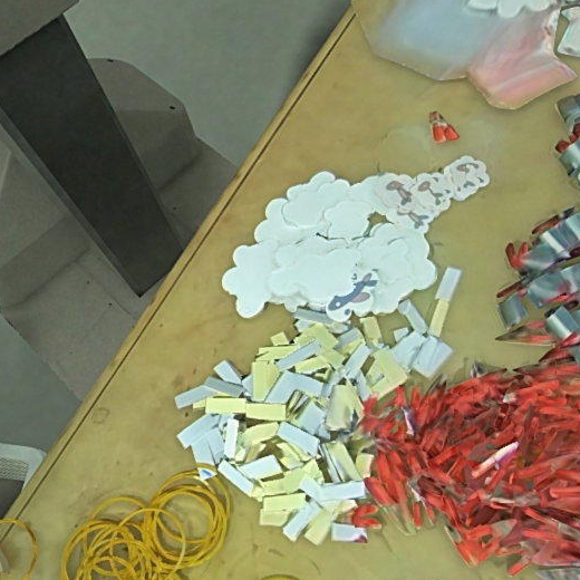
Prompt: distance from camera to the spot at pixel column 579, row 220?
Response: 41.3 cm.

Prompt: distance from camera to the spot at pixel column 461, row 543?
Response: 33.1 cm.

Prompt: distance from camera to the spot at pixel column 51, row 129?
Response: 69.5 cm.

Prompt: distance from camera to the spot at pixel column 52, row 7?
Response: 59.4 cm.

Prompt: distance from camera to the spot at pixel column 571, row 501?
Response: 32.4 cm.

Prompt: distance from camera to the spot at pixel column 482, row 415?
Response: 35.9 cm.

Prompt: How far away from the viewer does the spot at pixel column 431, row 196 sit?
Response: 45.0 cm.

